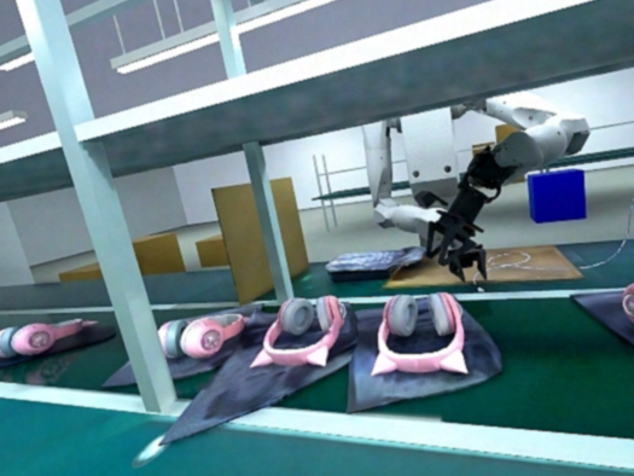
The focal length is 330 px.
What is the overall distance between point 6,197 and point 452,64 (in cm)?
185.1

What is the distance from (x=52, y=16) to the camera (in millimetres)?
571

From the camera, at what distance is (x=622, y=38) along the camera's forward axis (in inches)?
16.44

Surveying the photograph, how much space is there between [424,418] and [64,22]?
84.6 cm

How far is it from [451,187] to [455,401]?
2.891 ft

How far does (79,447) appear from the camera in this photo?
2.109 ft

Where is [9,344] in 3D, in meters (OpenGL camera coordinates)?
(-0.865, -0.305, -1.116)

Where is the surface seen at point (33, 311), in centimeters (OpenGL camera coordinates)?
(-124.6, -32.4, -172.1)

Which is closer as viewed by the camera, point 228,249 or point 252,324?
point 252,324

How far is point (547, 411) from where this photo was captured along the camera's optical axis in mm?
431

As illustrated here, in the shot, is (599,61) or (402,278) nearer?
(599,61)

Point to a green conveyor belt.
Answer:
(589, 394)

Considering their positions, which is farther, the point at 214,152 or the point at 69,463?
the point at 214,152

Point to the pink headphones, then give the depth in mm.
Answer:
(176,342), 849 mm

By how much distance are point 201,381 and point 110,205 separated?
398 millimetres

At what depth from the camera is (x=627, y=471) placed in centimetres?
32.6

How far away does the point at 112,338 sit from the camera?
113.3 cm

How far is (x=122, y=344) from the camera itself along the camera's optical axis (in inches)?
41.93

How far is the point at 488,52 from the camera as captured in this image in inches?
16.29
